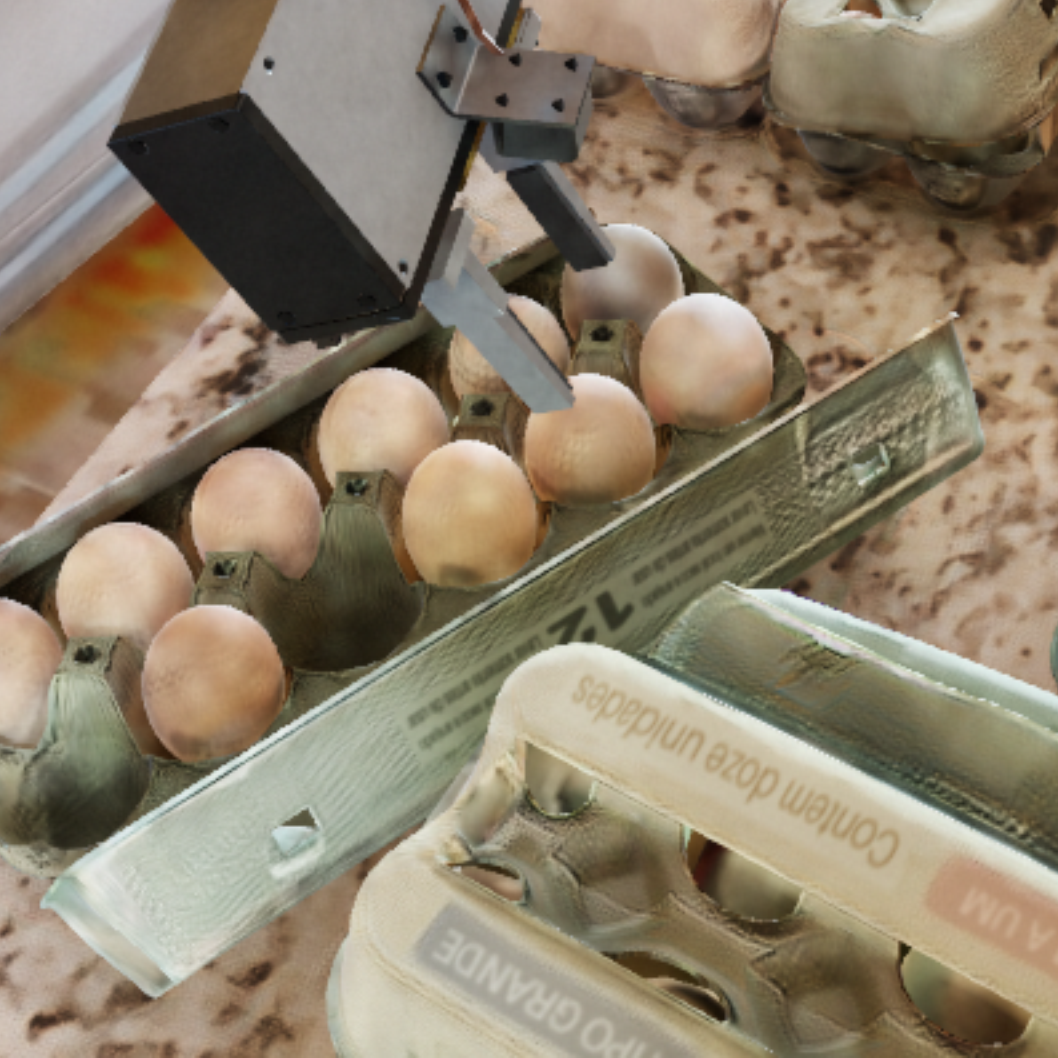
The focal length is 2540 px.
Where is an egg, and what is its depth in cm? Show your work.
Location: (702, 361)
Endpoints: (706, 293), (706, 428)
Size in the image = 428 - 293 = 135 px
True size ≈ 4.4 cm
Depth = focal length · true size / size in the image = 2540 · 4.4 / 135 = 82.8 cm
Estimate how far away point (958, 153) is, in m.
0.948
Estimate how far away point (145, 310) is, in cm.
230.8
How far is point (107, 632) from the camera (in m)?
0.773
